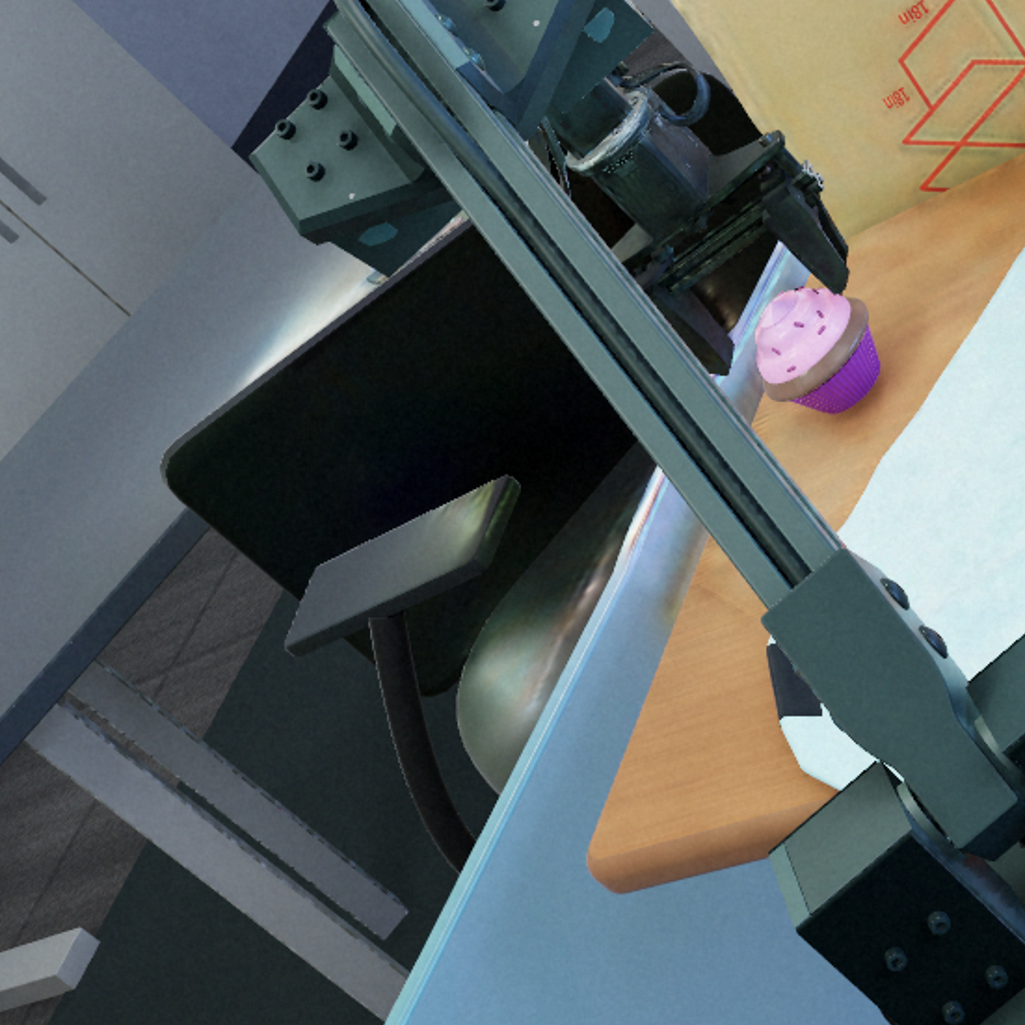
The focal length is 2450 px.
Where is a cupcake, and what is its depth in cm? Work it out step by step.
Position in the image: (800, 328)
Edge pixels: (817, 288), (817, 411)
Size in the image = 411 − 288 = 123 px
Physical size ≈ 4.9 cm
Distance from the camera = focal length × physical size / size in the image = 2450 × 4.9 / 123 = 97.6 cm
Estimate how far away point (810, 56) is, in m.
1.06
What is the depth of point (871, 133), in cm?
106.7
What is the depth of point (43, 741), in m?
1.86
